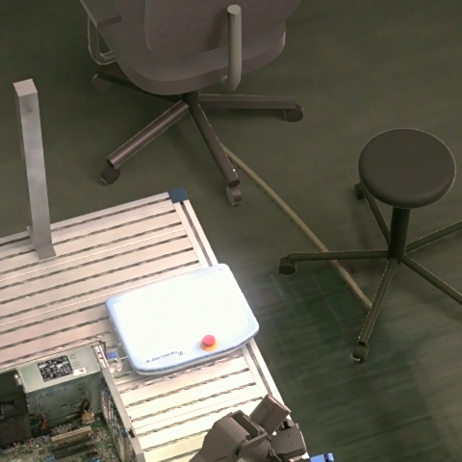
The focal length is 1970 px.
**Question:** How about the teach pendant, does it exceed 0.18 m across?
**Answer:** Yes.

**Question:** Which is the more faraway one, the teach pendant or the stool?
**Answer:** The stool.

